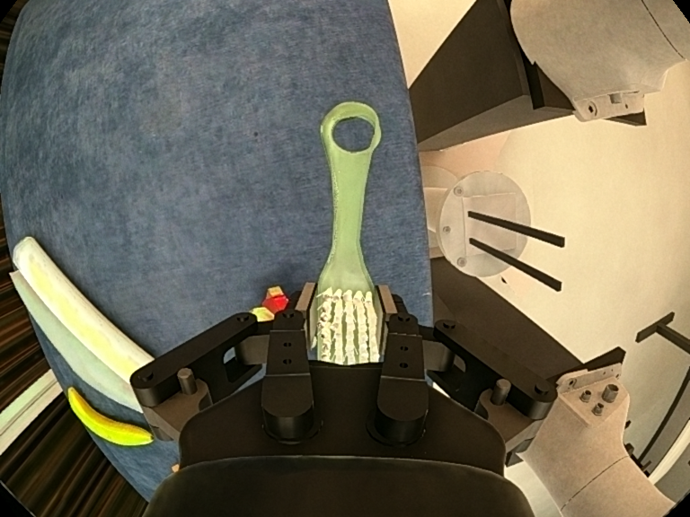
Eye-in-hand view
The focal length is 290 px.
What's the distance between the white paper roll at pixel (x=85, y=349) and point (x=170, y=263)?

0.219 m

Depth reading at the white paper roll at pixel (x=85, y=349)?

0.267 m

Tell me the distance between the green brush at pixel (x=355, y=340) and point (x=21, y=226).

0.511 m

